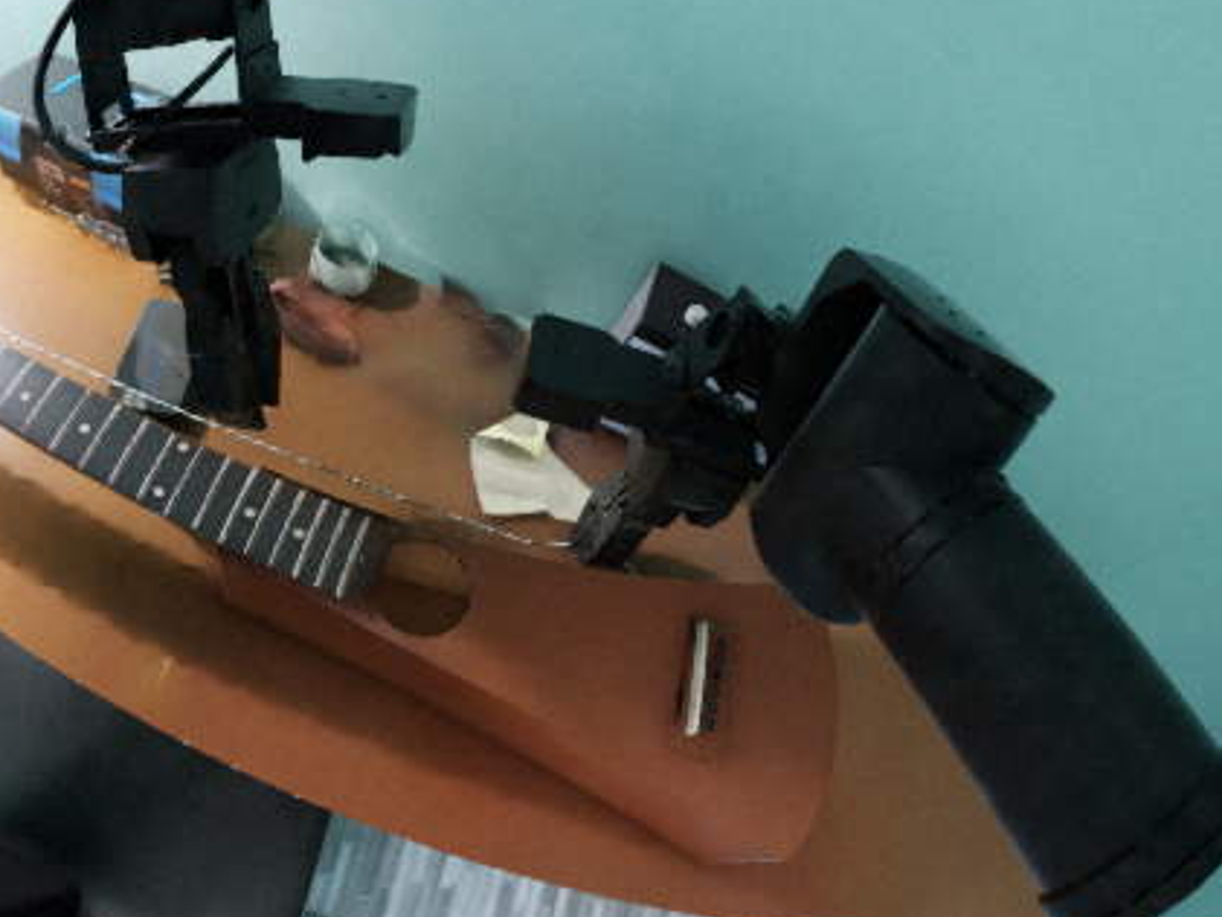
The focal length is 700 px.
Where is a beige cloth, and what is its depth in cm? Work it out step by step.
Pixel: (518, 468)
Edge pixels: (470, 460), (571, 471)
Size in the image = √((571 − 470)² + (471 − 460)²) = 102 px
Physical size ≈ 8.5 cm
Distance from the camera = focal length × physical size ÷ size in the image = 700 × 8.5 ÷ 102 = 58.3 cm
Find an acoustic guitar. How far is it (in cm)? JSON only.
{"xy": [732, 744], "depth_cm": 39.5}
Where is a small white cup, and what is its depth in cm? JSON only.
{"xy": [355, 262], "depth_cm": 62.4}
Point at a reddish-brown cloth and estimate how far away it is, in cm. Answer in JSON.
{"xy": [309, 314], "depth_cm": 56.9}
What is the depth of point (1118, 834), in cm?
11.8
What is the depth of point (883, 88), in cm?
40.3
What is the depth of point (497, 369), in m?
0.614
